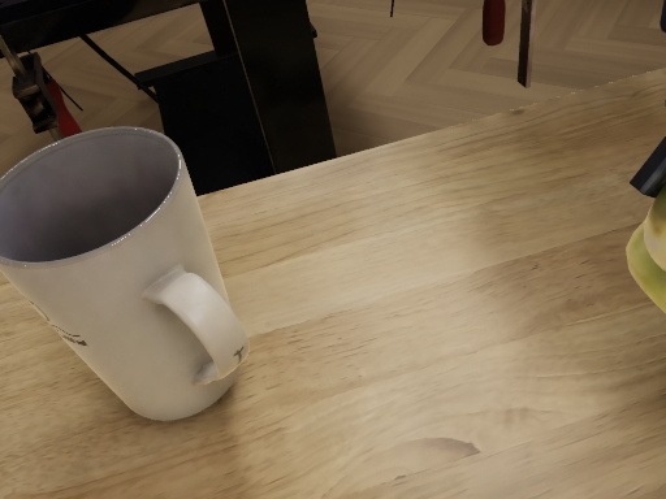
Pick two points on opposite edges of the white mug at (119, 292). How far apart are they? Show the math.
True size: about 14.2 cm
Edge pixels: (65, 138), (165, 420)
Apparent size = sqrt((165 - 65)^2 + (420 - 138)^2) = 299 px
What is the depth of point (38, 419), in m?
0.325
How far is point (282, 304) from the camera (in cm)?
35.6
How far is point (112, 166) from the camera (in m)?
0.284
